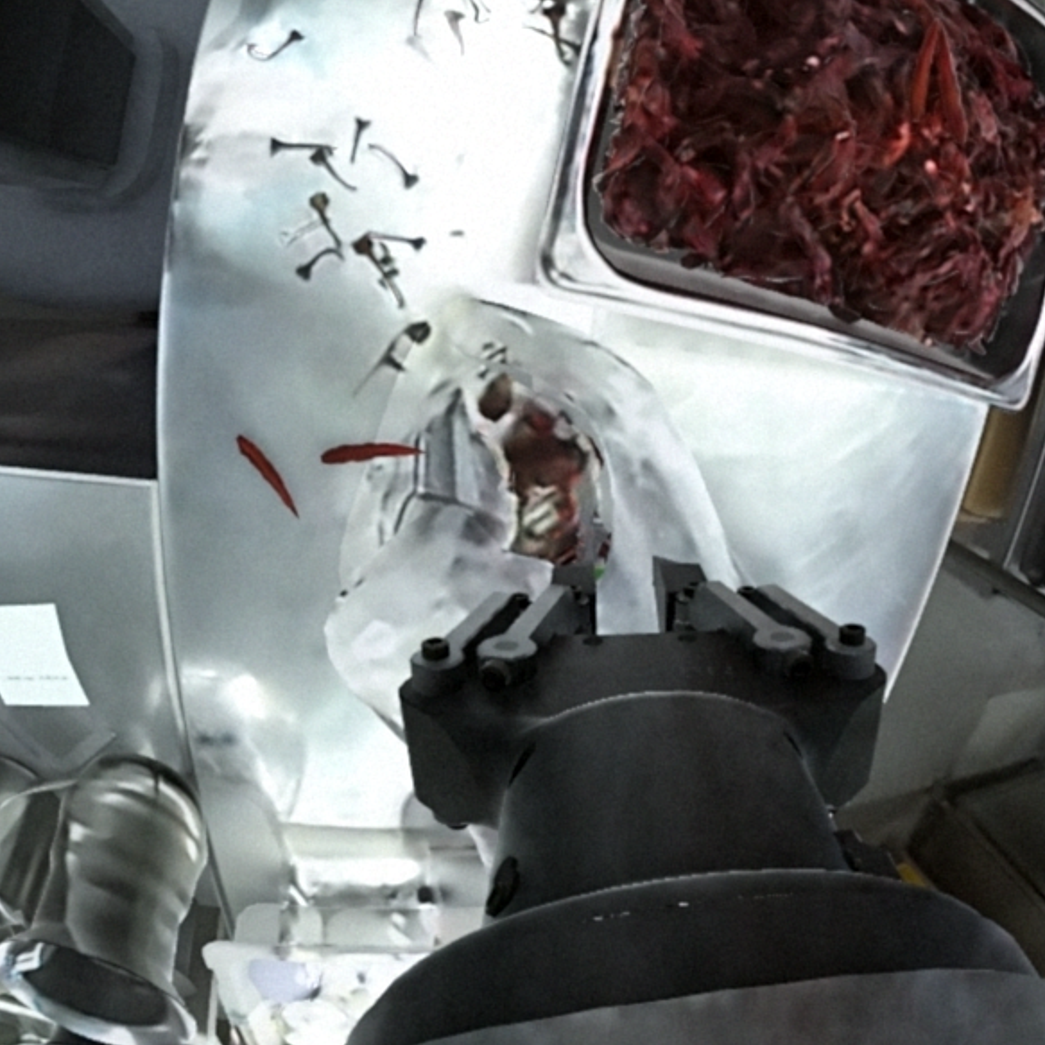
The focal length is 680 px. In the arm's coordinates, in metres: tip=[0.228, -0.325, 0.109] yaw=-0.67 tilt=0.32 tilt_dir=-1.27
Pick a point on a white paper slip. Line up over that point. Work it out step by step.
White paper slip: pixel (31, 660)
Spot straight below the gripper: (528, 426)
Offset right in the image: about -0.377 m
Offset up in the image: about -0.128 m
Image right, in the arm's axes = (cos(yaw), sin(yaw)) = (cos(-0.67), sin(-0.67)) = (0.784, -0.621)
Image up, in the arm's axes = (-sin(yaw), cos(yaw)) = (0.621, 0.784)
Move = offset right * image right + offset up * image up = -0.377 * (0.784, -0.621) + (-0.128) * (0.621, 0.784) = (-0.375, 0.134) m
Target = tip + move = (0.228, -0.325) + (-0.375, 0.134) = (-0.147, -0.191) m
Length of the move = sqrt((-0.375)^2 + 0.134^2) = 0.398 m
Lined up to begin with (within 0.02 m)? 0.398 >= 0.02, so no
